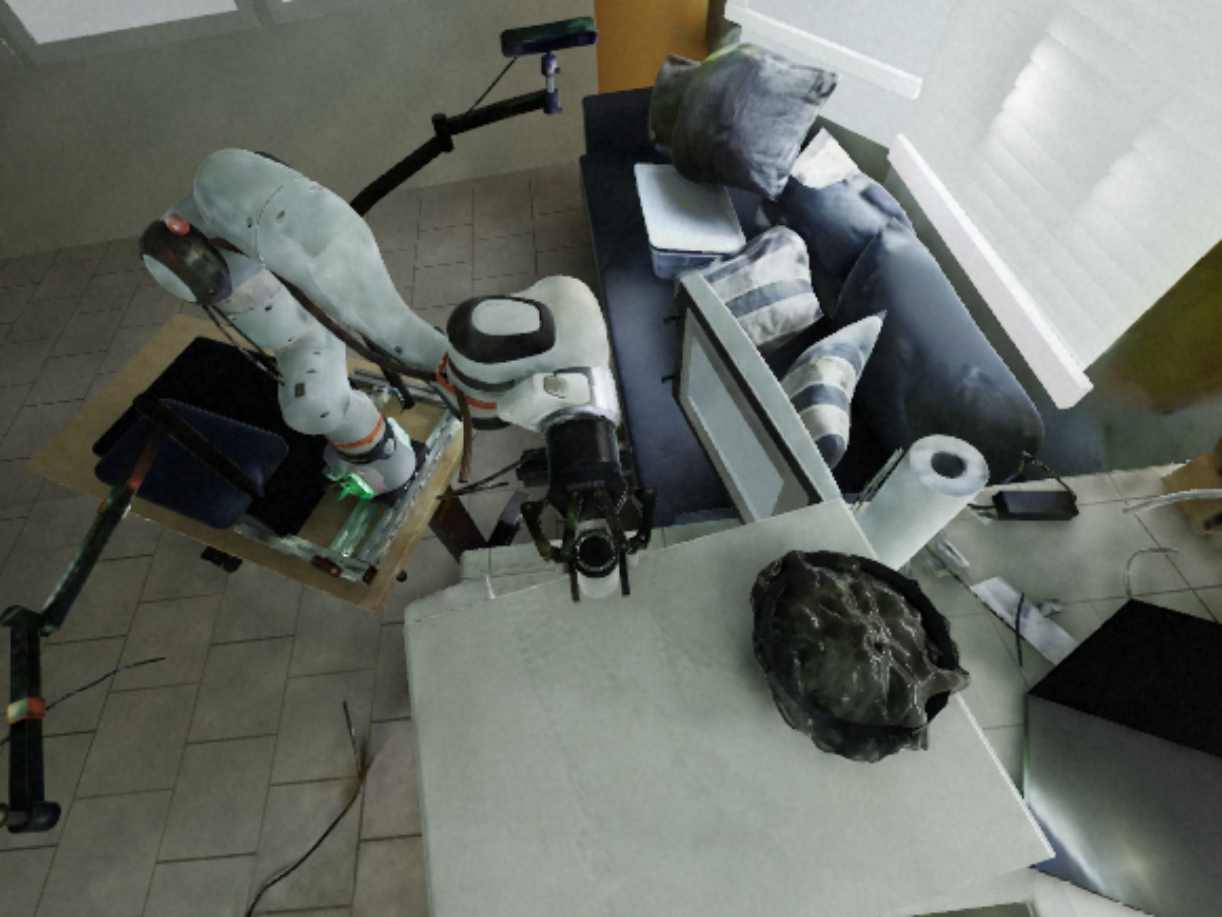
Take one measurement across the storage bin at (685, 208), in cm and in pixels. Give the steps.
Real span: about 30.8 cm
Edges: (643, 208), (732, 208)
Apparent span = 732 - 643 = 89 px
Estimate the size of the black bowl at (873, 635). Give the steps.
Real span: about 17.4 cm
Edges: (768, 685), (943, 617)
Apparent span = sqrt((943 - 768)^2 + (685 - 617)^2) = 188 px
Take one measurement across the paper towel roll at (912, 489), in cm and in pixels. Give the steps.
Real span: about 9.0 cm
Edges: (893, 470), (945, 522)
Apparent span = sqrt((945 - 893)^2 + (522 - 470)^2) = 74 px
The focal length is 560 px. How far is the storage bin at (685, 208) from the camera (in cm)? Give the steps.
Distance = focal length * real span / apparent span = 560 * 30.8 / 89 = 193.8 cm
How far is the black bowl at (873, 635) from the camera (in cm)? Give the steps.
Distance = focal length * real span / apparent span = 560 * 17.4 / 188 = 51.8 cm
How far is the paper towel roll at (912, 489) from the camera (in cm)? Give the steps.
Distance = focal length * real span / apparent span = 560 * 9.0 / 74 = 68.1 cm
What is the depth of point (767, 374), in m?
0.76
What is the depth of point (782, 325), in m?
1.61
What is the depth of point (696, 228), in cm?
188.2
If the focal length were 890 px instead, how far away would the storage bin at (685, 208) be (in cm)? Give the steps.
Distance = focal length * real span / apparent span = 890 * 30.8 / 89 = 308.0 cm
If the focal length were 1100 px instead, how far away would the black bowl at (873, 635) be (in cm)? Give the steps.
Distance = focal length * real span / apparent span = 1100 * 17.4 / 188 = 101.8 cm
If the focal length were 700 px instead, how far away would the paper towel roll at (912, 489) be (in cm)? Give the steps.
Distance = focal length * real span / apparent span = 700 * 9.0 / 74 = 85.1 cm
